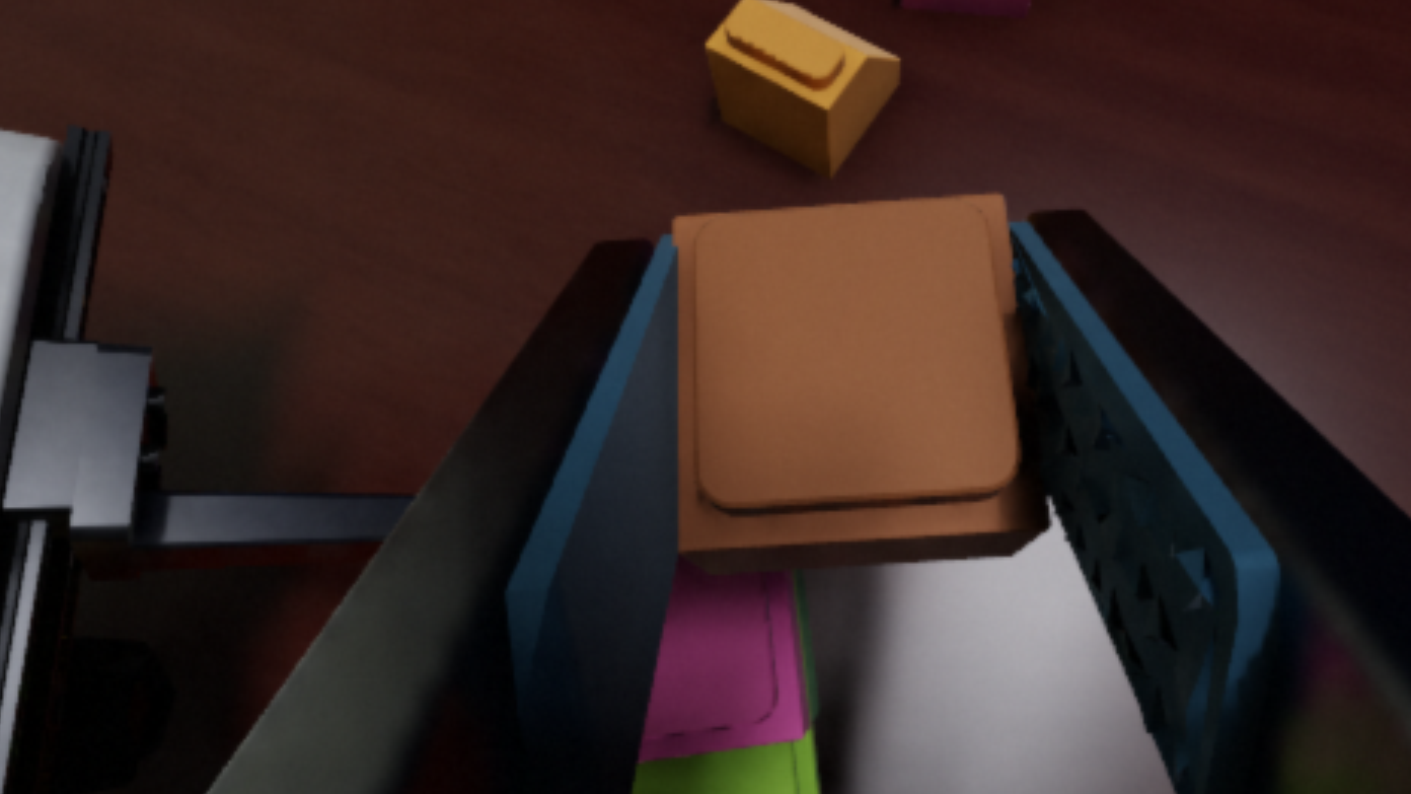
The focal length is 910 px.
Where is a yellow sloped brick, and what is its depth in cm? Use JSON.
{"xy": [767, 62], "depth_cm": 19.3}
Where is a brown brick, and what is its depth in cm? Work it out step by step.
Pixel: (822, 366)
Opposite edges: (844, 204), (867, 565)
Size in the image = sqrt((867 - 844)^2 + (565 - 204)^2) = 362 px
Actual size ≈ 3.3 cm
Depth = focal length * actual size / size in the image = 910 * 3.3 / 362 = 8.3 cm
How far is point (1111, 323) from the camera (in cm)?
6.5
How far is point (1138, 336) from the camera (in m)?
0.062
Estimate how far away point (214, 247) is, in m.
0.218
